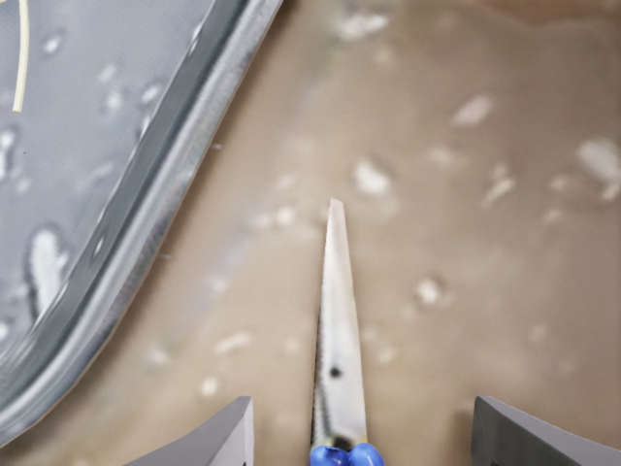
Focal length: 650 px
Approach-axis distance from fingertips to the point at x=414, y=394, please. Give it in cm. 0.9 centimeters
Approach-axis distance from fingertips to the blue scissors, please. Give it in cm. 1.2 centimeters
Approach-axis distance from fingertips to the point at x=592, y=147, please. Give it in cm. 3.5 centimeters
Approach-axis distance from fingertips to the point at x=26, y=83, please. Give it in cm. 3.8 centimeters
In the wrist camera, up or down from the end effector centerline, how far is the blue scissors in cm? 1.6 centimeters up
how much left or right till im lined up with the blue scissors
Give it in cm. 0.5 centimeters to the left
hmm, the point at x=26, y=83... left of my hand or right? Left
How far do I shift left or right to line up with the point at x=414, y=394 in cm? 1.2 centimeters to the right
